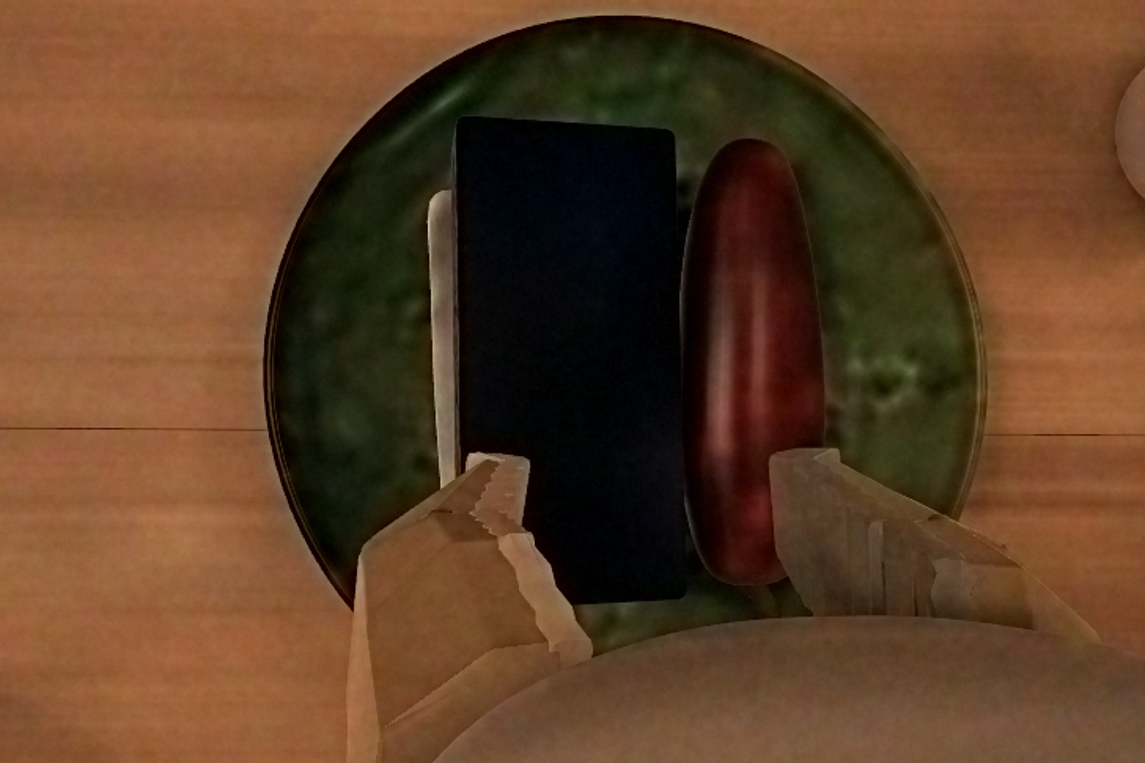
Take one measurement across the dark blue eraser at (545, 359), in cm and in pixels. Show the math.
Actual size ≈ 5.9 cm
Opposite edges: (453, 362), (680, 356)
Size in pixels = √((680 − 453)² + (362 − 356)²) = 227 px
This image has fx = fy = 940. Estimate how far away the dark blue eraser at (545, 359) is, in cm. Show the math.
Depth = focal length × actual size ÷ size in pixels = 940 × 5.9 ÷ 227 = 24.4 cm
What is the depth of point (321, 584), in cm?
30.4
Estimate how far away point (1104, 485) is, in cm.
31.6
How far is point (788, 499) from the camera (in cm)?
18.5
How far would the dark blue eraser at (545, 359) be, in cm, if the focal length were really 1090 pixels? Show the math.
Depth = focal length × actual size ÷ size in pixels = 1090 × 5.9 ÷ 227 = 28.3 cm
